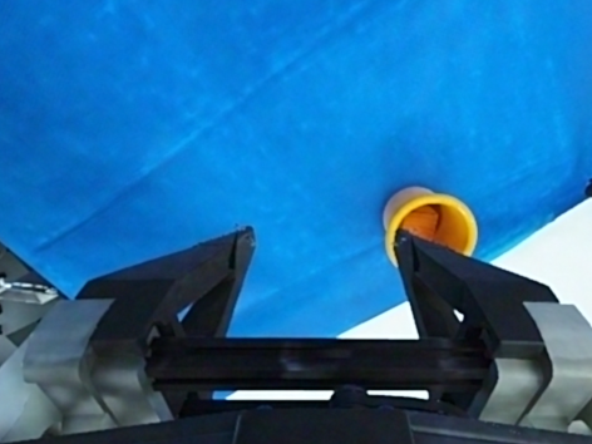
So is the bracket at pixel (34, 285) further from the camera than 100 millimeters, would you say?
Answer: Yes.
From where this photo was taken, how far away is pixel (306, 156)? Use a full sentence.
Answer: The distance from the camera to pixel (306, 156) is 269 millimeters.
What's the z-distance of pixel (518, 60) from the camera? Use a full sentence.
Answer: The estimated depth of pixel (518, 60) from the camera is 230 millimeters.
